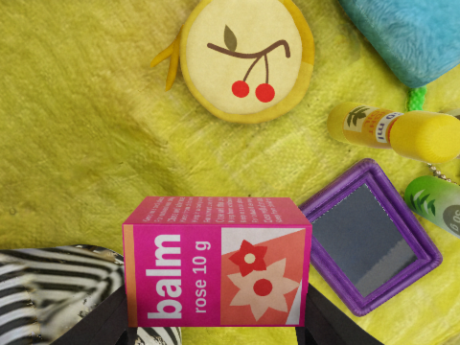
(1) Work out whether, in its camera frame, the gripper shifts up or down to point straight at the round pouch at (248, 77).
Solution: up
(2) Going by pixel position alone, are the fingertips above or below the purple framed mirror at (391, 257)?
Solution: below
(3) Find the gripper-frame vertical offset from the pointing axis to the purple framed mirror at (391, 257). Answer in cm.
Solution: 9.2 cm down
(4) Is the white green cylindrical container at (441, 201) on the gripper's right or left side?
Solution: right
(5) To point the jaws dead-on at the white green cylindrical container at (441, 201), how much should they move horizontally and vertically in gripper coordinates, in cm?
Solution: 15.5 cm right, 2.5 cm down
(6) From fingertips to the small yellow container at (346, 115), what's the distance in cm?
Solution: about 15.6 cm
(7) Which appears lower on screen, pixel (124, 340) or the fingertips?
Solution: pixel (124, 340)
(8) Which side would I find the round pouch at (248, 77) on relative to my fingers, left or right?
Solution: right
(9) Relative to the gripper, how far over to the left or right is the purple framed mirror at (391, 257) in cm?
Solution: 14.6 cm right
